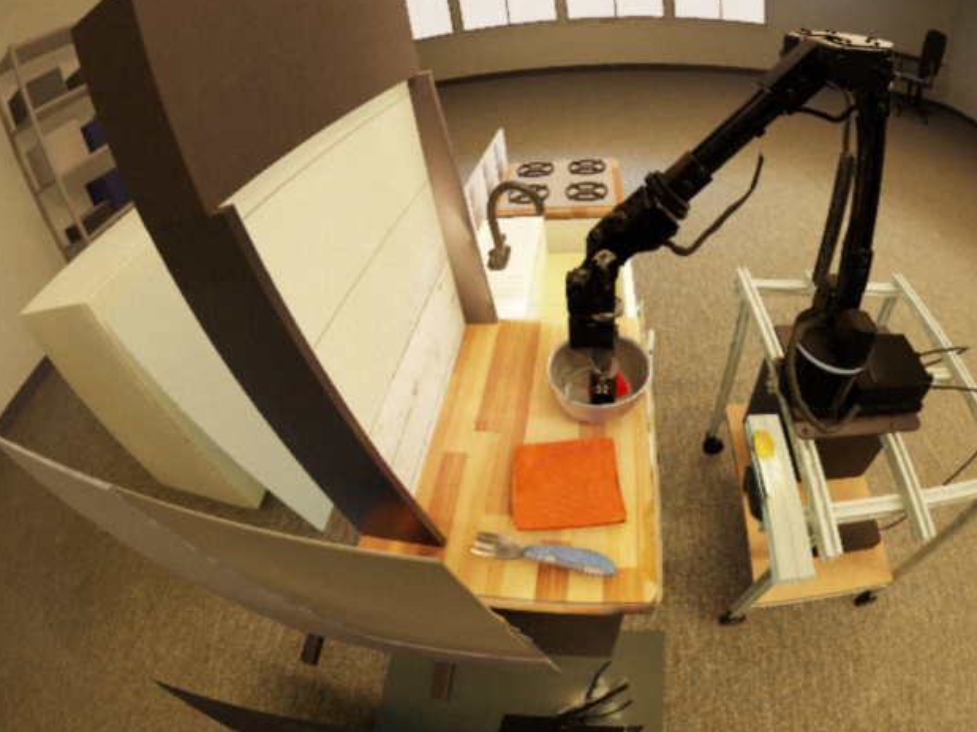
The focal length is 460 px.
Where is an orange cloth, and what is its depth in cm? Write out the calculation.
Position in the image: (557, 503)
Edges: (510, 489), (617, 480)
Size in pixels = √((617 − 510)² + (489 − 480)²) = 107 px
Real size ≈ 10.6 cm
Depth = focal length × real size ÷ size in pixels = 460 × 10.6 ÷ 107 = 45.6 cm
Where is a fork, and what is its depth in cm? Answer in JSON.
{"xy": [595, 562], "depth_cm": 36.3}
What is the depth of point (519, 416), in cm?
51.6
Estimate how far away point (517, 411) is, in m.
0.52
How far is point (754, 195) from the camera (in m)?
2.00
